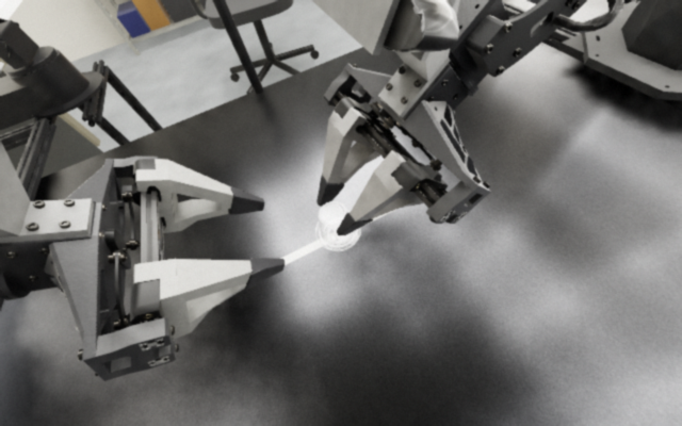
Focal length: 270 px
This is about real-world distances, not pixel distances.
[request] Calculate the distance from pixel 238,99 to pixel 654,275.
[reply] 55.9 cm
[request] Tell me the distance between the camera and pixel 670,213.
[reply] 25.0 cm
[request] Does pixel 23,391 appear deeper in the image than pixel 238,99? Return a boolean.
[reply] false
